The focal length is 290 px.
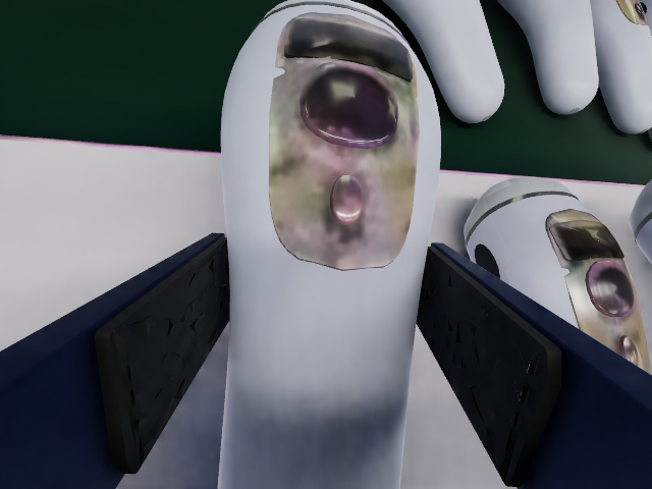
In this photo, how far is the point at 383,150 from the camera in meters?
0.07

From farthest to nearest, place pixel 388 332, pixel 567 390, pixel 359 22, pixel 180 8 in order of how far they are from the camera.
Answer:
1. pixel 180 8
2. pixel 359 22
3. pixel 388 332
4. pixel 567 390

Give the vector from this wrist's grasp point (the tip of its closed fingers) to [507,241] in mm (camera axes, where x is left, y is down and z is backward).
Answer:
(-85, -12, -47)

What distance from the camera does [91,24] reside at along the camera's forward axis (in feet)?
0.54

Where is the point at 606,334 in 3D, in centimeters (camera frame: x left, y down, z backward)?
(-11.5, 3.7, -12.0)

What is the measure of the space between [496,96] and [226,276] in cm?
22.1

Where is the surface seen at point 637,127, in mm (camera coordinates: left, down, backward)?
(-291, -109, -275)

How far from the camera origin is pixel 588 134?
10.87 inches

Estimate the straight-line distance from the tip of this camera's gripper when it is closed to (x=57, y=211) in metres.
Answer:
0.12

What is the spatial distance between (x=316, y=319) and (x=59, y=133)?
0.16m

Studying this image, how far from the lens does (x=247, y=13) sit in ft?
0.66

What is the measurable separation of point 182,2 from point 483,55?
0.659 feet

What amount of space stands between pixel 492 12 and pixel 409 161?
0.34 metres

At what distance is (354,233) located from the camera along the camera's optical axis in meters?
0.07

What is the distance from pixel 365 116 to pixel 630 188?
1.027 ft

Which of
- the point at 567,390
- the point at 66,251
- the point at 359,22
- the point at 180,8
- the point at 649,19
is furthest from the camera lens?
the point at 649,19

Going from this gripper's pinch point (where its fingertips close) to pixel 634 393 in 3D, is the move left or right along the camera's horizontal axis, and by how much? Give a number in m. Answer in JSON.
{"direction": "right", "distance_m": 0.032}

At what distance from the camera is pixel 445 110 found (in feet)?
0.75

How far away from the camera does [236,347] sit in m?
0.07

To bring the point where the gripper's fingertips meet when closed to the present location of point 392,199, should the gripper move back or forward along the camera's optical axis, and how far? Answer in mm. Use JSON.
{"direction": "back", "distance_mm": 21}

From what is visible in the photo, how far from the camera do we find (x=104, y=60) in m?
0.16

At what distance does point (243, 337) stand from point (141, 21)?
0.689 ft

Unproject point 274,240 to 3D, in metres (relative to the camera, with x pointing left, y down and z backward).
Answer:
(0.011, -0.001, -0.065)

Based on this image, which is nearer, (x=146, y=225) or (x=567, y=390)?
(x=567, y=390)

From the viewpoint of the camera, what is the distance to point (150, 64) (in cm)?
16.7

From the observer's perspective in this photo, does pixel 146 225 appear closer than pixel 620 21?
Yes
